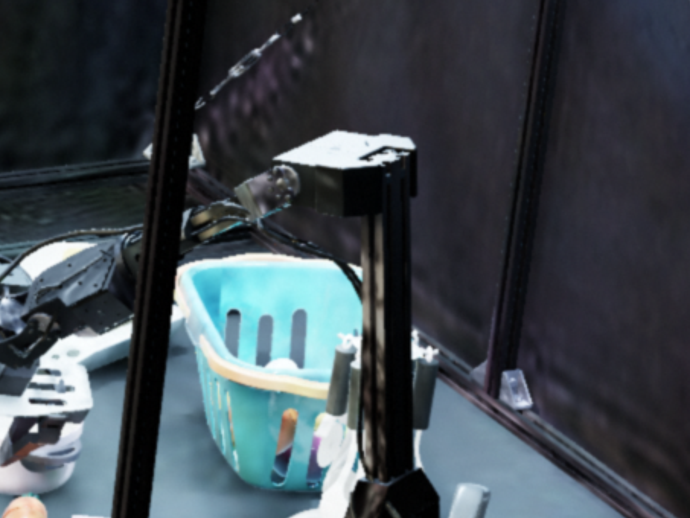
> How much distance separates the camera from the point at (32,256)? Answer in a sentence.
The distance from the camera to the point at (32,256) is 4.20 m.
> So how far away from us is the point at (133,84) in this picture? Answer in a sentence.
The range from the camera to the point at (133,84) is 4.55 m.
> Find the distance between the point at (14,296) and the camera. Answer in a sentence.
The z-distance from the camera to the point at (14,296) is 3.66 m.
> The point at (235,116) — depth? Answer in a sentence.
In camera coordinates, the point at (235,116) has a depth of 4.51 m.
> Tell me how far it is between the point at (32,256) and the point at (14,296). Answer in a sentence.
The actual distance between the point at (32,256) and the point at (14,296) is close to 0.54 m.
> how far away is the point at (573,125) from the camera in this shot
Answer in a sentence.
Measured from the camera, the point at (573,125) is 4.01 m away.
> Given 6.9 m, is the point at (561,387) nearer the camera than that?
Yes
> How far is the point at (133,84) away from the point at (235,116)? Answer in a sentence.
Between the point at (133,84) and the point at (235,116), the distance is 0.12 m.
